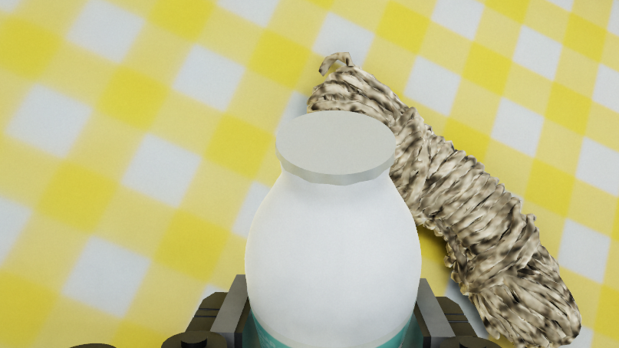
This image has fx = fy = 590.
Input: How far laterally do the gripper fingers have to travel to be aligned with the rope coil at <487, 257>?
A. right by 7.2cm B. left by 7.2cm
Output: A
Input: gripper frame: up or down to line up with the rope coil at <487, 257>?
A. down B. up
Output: A
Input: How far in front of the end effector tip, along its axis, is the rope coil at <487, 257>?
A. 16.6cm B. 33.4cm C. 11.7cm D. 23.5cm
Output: C
